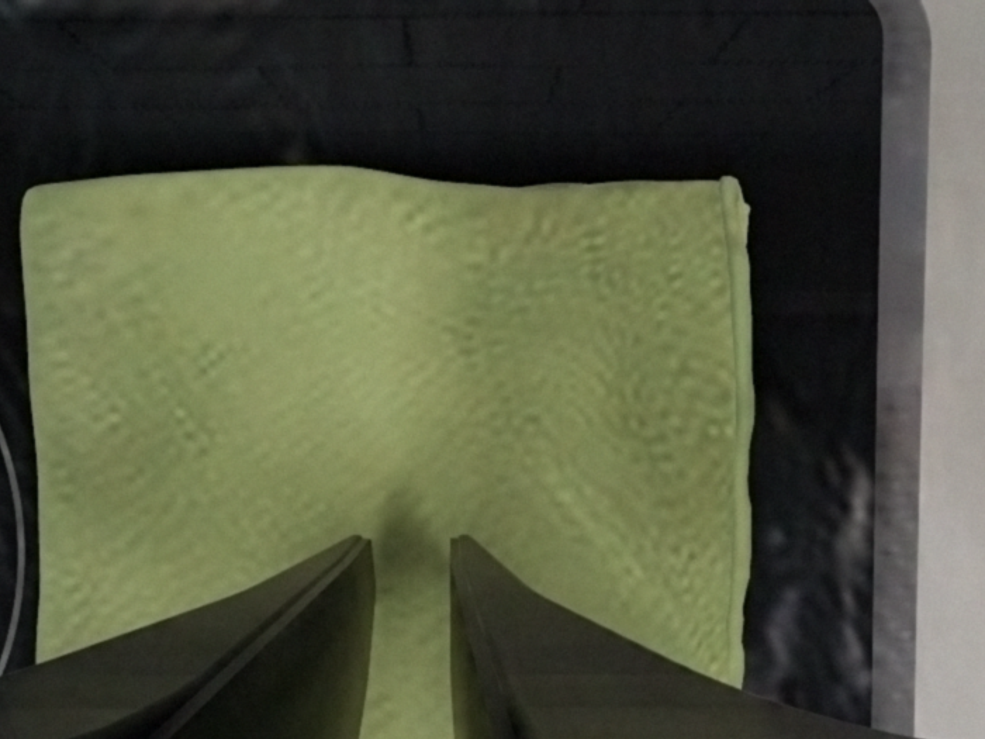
**What's the sideways correction so the jaws line up with the surface at [958, 268]?**
About 8.7 cm to the right, I think.

**In this wrist-cam shot, is the surface at [709, 40] on the left or the right side of the fingers?**
Going by the photo, right.

**Would a move to the left bring the gripper in line with the surface at [144, 159]?**
yep

**Would the surface at [958, 268] remain out ahead of the end effector after it moves 2 cm forward?**
yep

**From where this photo was taken, how far away is the surface at [709, 40]?**
Its depth is about 12.1 cm.

